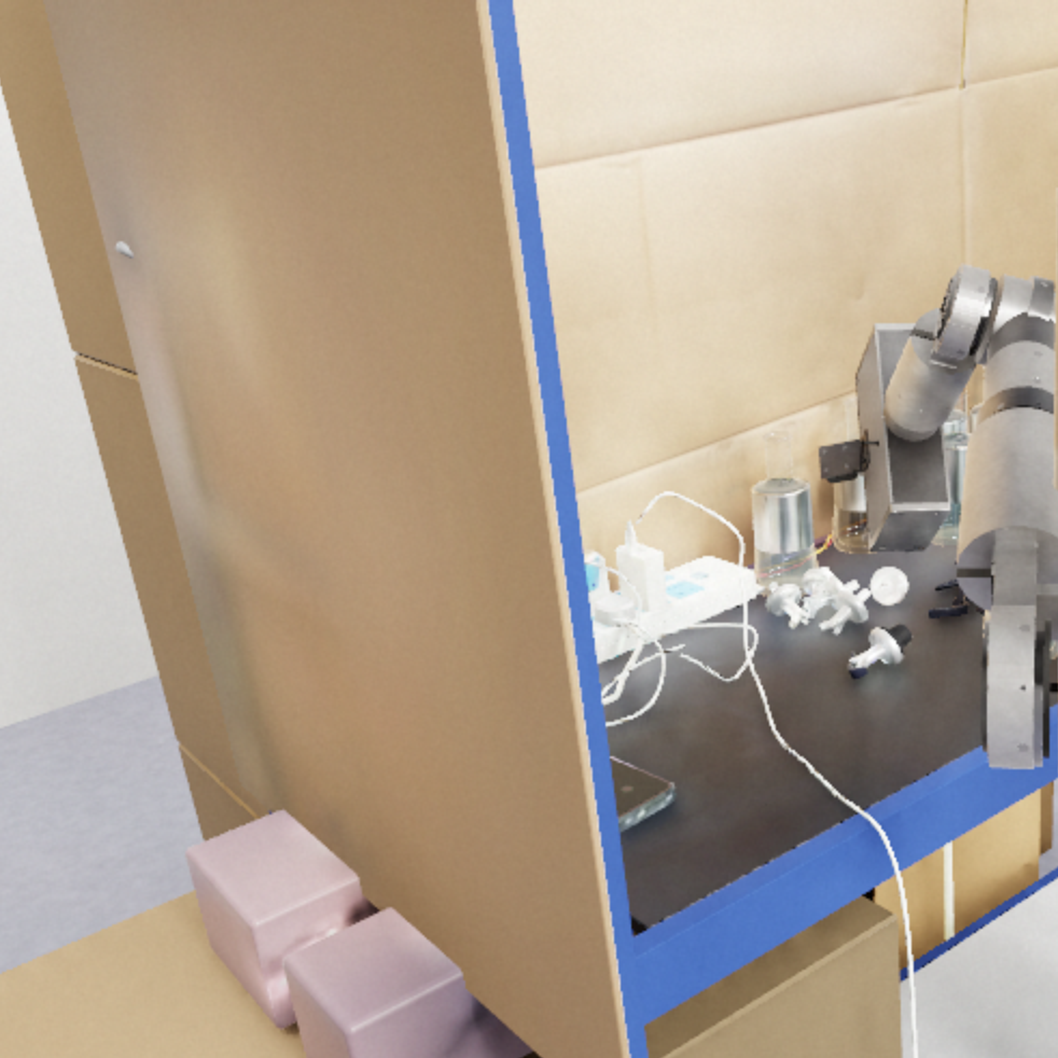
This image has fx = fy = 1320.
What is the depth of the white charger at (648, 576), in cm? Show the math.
Real span ≈ 7.1 cm
Endpoints: (624, 538), (667, 604)
Apparent span = √((667 - 624)² + (604 - 538)²) = 79 px
Depth = focal length × real span / apparent span = 1320 × 7.1 / 79 = 118.6 cm
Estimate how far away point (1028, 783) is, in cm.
99.2
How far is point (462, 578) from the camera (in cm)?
64.7
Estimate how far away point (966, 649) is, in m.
1.127
